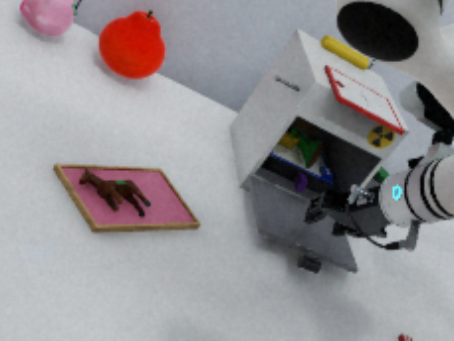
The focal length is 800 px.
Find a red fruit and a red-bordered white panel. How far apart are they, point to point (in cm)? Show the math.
Red fruit: at (137, 32), depth ≈ 100.3 cm
Red-bordered white panel: at (359, 100), depth ≈ 95.3 cm
Gap in the image plane ≈ 29.1 cm
Depth gap = 100.3 − 95.3 = 5.0 cm
Distance = √(gap in the image plane² + depth gap²) = √(29.1² + 5.0²) = 29.5 cm
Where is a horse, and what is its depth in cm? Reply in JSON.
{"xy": [112, 189], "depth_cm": 79.4}
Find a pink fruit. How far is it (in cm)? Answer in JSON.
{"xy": [48, 20], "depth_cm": 96.4}
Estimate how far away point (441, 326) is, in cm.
104.1
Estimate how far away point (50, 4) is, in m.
0.961
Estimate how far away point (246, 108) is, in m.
1.084
